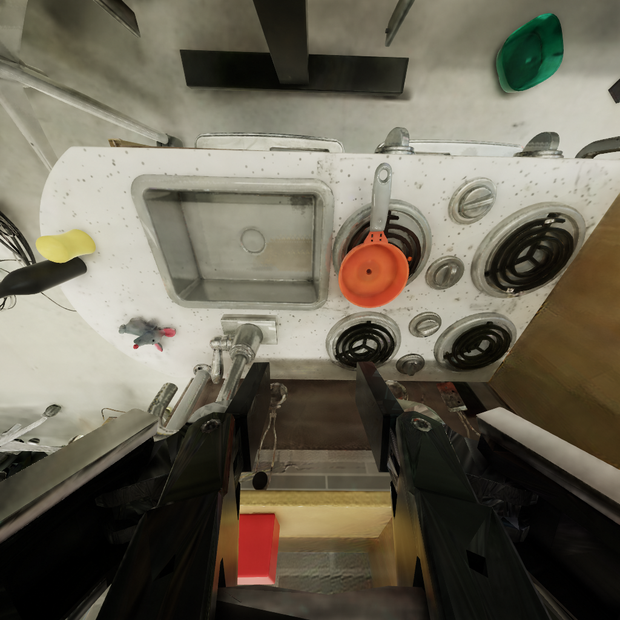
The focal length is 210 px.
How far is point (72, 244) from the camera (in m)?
0.27
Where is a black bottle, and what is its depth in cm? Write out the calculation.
Pixel: (63, 272)
Opposite edges: (37, 262), (45, 290)
Size in the image = √((45 − 37)² + (290 − 262)²) = 29 px
True size ≈ 3.6 cm
Distance = focal length × true size ÷ size in the image = 210 × 3.6 ÷ 29 = 26.1 cm
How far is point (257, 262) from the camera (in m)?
0.38
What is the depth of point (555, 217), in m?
0.27
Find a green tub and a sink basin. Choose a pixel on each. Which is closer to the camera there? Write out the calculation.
Green tub: at (529, 60), depth ≈ 58.6 cm
Sink basin: at (191, 247), depth ≈ 36.4 cm
Depths: 36.4 < 58.6
Closer to the camera: sink basin
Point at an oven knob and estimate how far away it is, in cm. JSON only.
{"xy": [542, 143], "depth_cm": 27.3}
